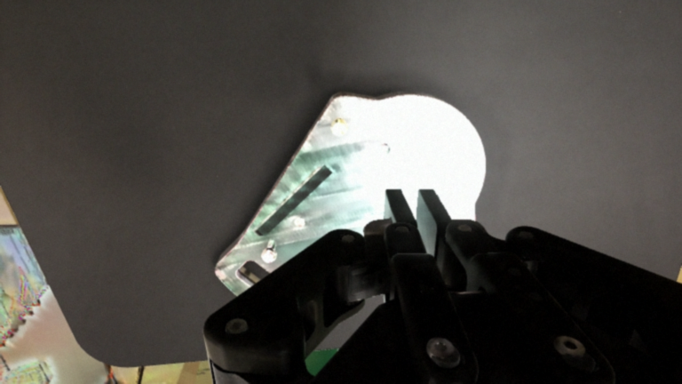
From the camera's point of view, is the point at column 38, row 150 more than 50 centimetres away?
No.
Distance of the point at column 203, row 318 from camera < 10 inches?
No.
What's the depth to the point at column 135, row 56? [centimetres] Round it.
About 31 centimetres.
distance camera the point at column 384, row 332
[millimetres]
About 85 millimetres.
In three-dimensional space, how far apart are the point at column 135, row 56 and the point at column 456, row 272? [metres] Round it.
About 0.31 metres.
